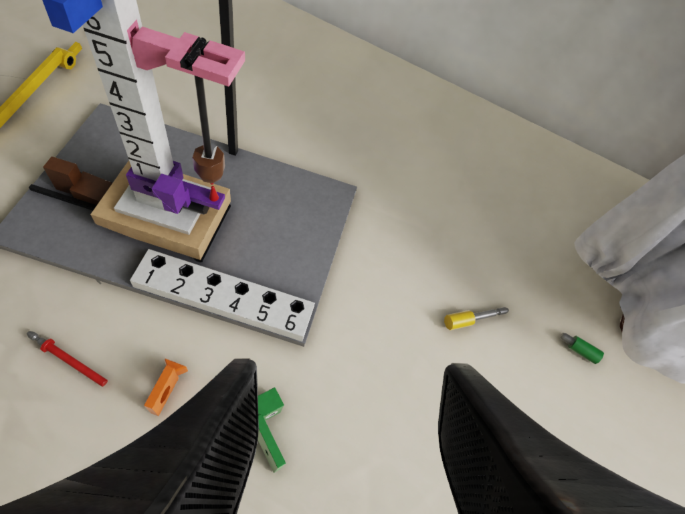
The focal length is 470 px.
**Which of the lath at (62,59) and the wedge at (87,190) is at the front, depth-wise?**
The wedge.

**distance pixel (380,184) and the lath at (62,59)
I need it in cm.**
~38.6 cm.

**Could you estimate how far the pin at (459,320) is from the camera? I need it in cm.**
~44.5 cm.

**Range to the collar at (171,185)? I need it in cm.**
~36.5 cm.

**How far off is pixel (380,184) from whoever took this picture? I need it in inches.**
~21.0 in.

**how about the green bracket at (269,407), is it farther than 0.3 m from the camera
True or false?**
True.

